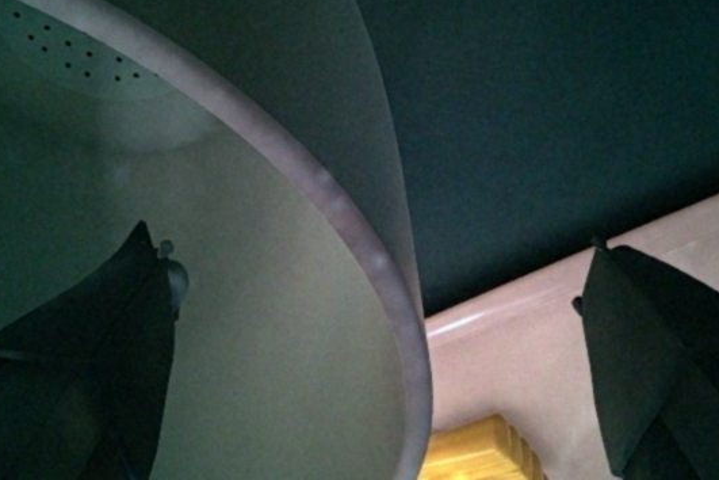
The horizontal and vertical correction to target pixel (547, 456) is 5.6 cm right and 14.5 cm down.
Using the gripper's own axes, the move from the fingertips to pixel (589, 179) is 5.2 cm right, 3.3 cm down and 9.2 cm forward.
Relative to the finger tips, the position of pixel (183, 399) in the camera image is lower.
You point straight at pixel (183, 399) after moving 3.8 cm left and 4.7 cm down.
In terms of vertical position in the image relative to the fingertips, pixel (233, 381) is further down.
